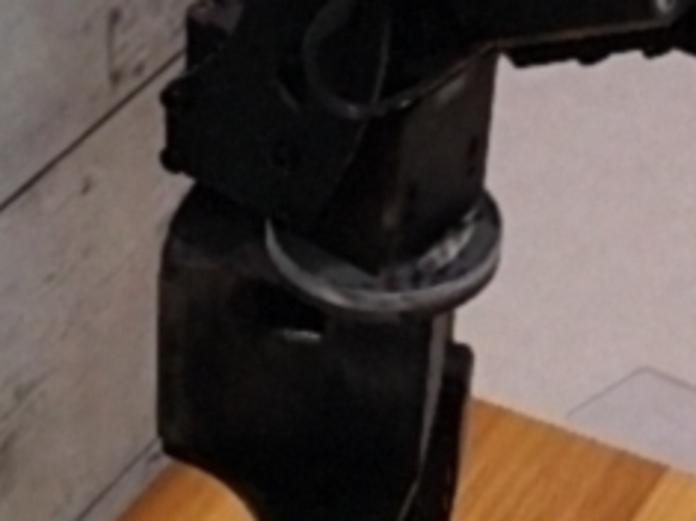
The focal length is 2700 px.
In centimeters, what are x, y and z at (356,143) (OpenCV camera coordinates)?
(0.1, -1.8, 41.9)

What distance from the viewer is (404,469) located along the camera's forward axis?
47.0cm

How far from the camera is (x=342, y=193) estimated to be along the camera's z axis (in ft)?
1.431

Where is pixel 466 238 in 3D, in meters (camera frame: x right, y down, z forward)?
(0.020, -0.004, 0.451)

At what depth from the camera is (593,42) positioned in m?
0.361

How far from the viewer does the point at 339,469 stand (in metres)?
0.473

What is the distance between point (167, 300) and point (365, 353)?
1.35 inches

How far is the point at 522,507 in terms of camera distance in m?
0.669

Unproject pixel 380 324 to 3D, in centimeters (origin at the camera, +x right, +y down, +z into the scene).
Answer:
(0.5, 1.1, 45.1)

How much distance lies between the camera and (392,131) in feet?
1.386

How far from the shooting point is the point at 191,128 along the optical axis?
0.441 metres

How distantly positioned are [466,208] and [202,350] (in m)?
0.051

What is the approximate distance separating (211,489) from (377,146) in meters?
0.260

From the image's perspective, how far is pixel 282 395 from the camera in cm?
46.5

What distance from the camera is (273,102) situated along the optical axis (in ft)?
1.395
